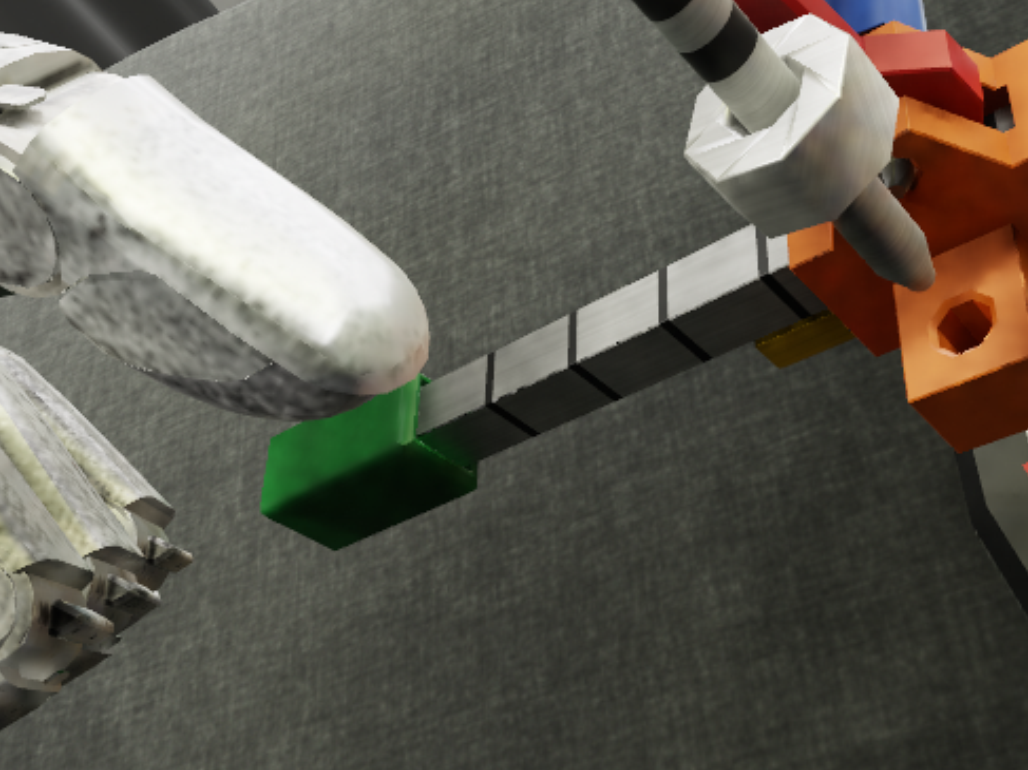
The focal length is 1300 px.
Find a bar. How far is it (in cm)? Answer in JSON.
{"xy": [505, 412], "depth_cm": 24.3}
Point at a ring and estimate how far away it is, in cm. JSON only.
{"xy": [805, 144], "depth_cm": 14.4}
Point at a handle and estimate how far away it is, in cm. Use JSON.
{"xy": [326, 475], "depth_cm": 25.7}
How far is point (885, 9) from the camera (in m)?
0.189
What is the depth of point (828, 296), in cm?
20.7
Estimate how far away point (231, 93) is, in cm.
57.0
